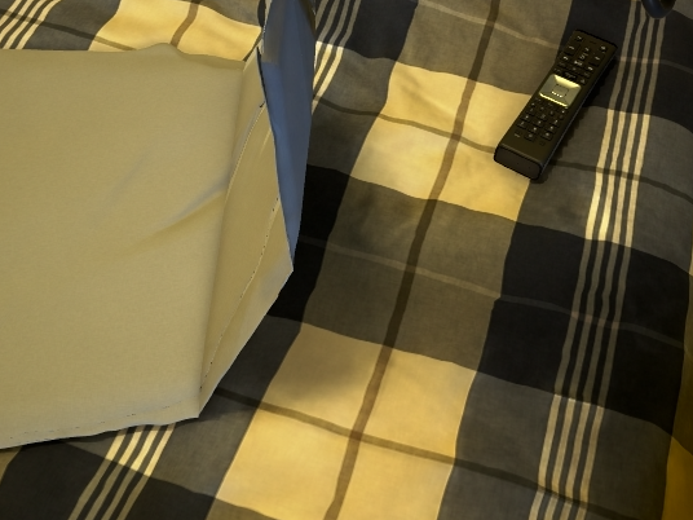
> From the camera's viewpoint, is the black remote control at (575, 67) closer in than the grey cloth at (5, 311)?
nope
> How far is the spot at pixel (618, 246) from me, looking through this camera? Report lengths in meters. Answer in a sentence.
The depth is 0.703 meters.
> Measure the spot at pixel (374, 48) to the black remote control at (575, 67), straight line. Report lengths in meters. Tell me briefly.
approx 0.203 meters
> Between the spot at pixel (641, 492) and the spot at pixel (374, 48), which is at greater depth? Answer in a sentence.
My answer is the spot at pixel (374, 48).
> Estimate how far from the lens the spot at pixel (385, 463) is. Report lengths in meters. Answer in a sentence.
I'd say 0.592 meters.
